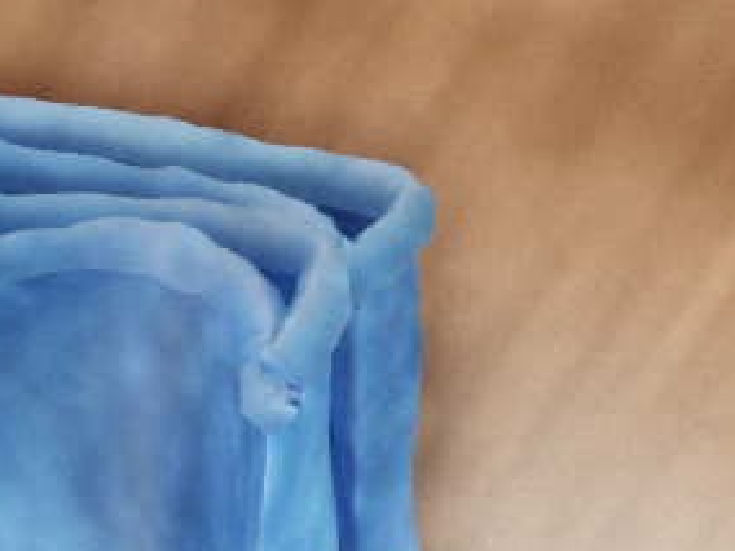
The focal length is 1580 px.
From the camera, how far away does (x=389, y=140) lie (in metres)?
0.083

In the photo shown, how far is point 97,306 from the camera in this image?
7.0 cm

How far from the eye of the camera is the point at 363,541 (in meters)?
0.070

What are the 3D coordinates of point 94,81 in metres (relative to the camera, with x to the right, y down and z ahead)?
(-0.014, -0.010, 0.083)

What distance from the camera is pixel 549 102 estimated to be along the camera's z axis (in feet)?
0.271

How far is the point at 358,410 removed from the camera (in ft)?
0.217

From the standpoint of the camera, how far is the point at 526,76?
82mm

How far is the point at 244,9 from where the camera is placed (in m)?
0.082

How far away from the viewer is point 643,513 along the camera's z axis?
88 mm

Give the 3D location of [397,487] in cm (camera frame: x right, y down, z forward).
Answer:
(0.1, 1.0, 7.1)

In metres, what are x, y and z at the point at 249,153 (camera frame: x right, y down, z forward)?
(-0.005, -0.005, 0.068)

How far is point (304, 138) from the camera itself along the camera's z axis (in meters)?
0.084

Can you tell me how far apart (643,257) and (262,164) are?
0.025 meters
